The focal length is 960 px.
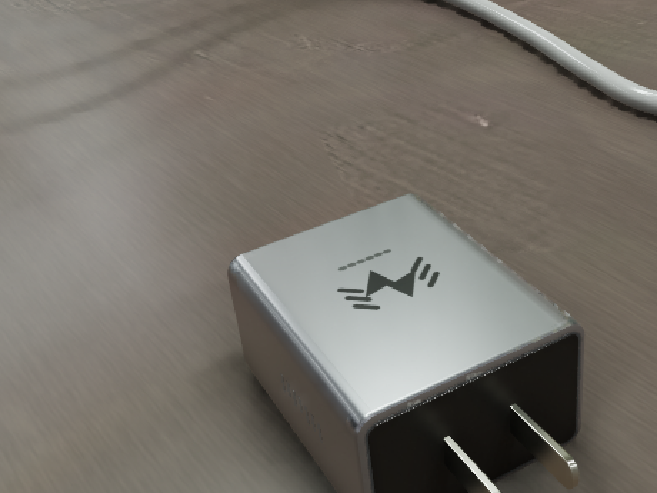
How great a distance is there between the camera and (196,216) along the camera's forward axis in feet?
0.803

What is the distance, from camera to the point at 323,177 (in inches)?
10.00

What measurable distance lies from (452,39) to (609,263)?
0.463 feet

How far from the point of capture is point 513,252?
215mm

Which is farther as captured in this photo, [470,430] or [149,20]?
[149,20]

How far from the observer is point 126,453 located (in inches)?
6.97

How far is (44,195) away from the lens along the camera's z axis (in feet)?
0.863

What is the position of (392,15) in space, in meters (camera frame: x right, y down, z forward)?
(0.024, -0.085, 0.351)

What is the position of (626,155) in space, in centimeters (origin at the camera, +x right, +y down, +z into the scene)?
(7.8, -2.4, 24.6)

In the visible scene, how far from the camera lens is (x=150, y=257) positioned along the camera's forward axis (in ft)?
0.757

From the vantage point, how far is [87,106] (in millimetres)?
310

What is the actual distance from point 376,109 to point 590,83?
2.54 inches

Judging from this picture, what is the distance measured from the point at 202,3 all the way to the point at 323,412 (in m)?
0.268

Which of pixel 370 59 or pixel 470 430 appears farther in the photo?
pixel 370 59

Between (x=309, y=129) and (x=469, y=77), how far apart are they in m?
0.056

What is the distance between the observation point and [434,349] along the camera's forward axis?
0.149 metres

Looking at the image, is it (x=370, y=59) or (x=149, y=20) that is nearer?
(x=370, y=59)

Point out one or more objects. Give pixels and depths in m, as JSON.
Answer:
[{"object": "silver charger adapter", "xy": [409, 307], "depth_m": 0.158}]
